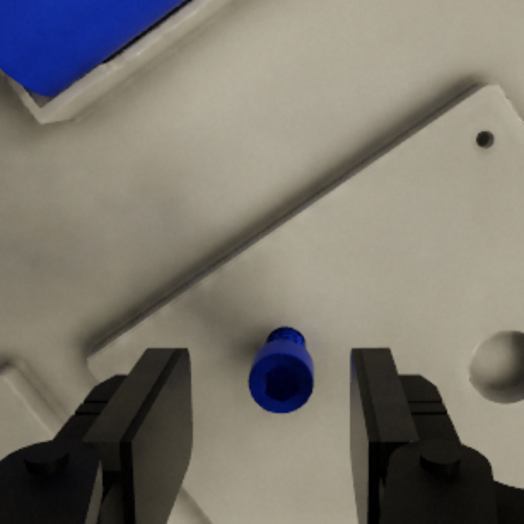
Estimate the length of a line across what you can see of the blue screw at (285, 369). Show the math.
Actual size ≈ 1.2 cm
Edge pixels: (251, 369), (313, 369)
Apparent size = 313 - 251 = 62 px
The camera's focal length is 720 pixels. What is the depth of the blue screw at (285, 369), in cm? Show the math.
Distance = focal length * actual size / apparent size = 720 * 1.2 / 62 = 13.9 cm
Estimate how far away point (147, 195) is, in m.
0.161
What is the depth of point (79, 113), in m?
0.156
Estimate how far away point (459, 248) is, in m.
0.156
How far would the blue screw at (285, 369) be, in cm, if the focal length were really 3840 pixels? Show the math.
Distance = focal length * actual size / apparent size = 3840 * 1.2 / 62 = 74.3 cm
